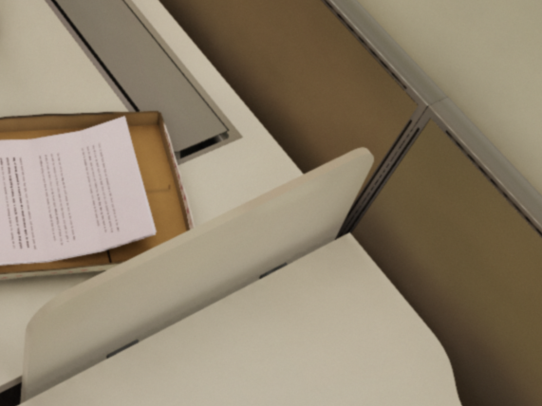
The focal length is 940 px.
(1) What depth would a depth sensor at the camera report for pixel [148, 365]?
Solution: 1.22 m
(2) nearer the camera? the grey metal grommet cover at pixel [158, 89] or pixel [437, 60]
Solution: Pixel [437, 60]
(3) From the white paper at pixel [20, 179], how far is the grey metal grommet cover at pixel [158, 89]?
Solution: 0.30 m
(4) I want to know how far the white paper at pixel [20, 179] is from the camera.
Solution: 1.31 m
